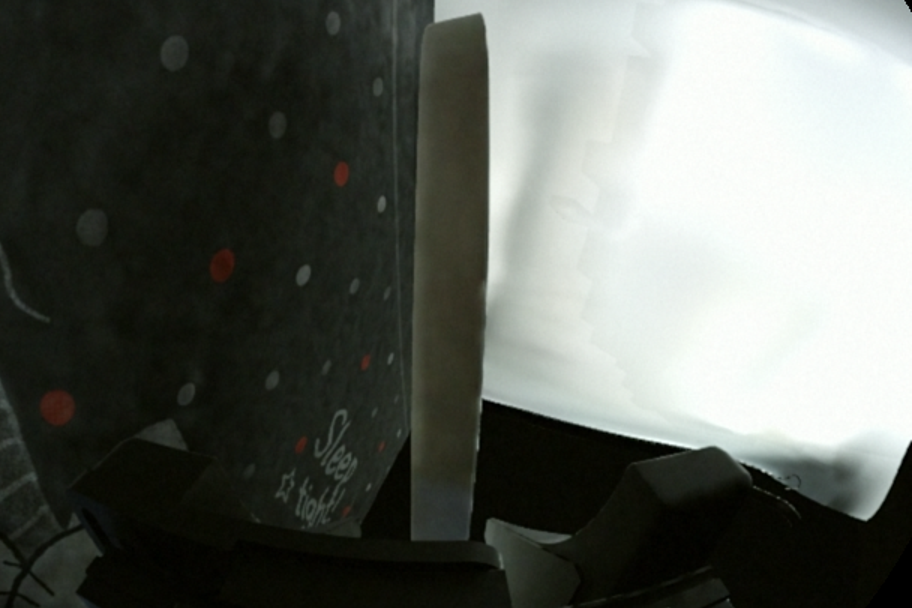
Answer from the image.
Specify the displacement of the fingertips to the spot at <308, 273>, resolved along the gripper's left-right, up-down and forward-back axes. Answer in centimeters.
left by 4.8 cm, then up by 9.7 cm, then forward by 4.4 cm

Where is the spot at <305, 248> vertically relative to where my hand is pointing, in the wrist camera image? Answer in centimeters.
up by 10.9 cm

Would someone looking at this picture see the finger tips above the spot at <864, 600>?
yes

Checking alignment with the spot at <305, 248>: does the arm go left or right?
left

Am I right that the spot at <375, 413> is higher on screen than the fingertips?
yes

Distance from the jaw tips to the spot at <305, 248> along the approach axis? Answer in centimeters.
4.0 cm

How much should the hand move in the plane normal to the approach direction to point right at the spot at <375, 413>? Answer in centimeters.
left by 3.9 cm, then down by 3.6 cm

